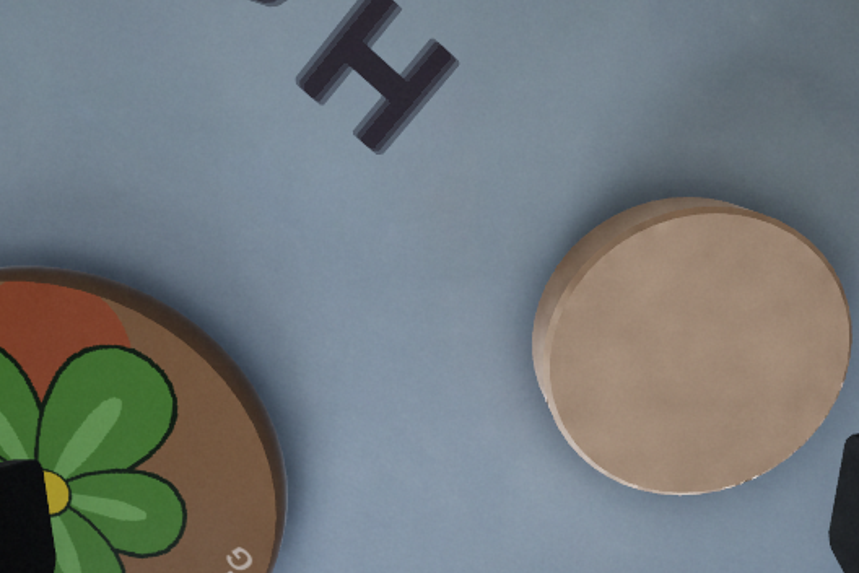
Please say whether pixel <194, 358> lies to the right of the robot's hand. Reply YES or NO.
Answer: NO.
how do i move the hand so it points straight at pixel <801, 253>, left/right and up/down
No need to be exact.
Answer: Right 7 cm, up 2 cm.
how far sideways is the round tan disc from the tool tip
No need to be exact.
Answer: Right 5 cm.
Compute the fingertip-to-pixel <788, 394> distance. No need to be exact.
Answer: ~8 cm.
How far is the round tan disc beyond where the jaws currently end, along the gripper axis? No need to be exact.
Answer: ~5 cm.
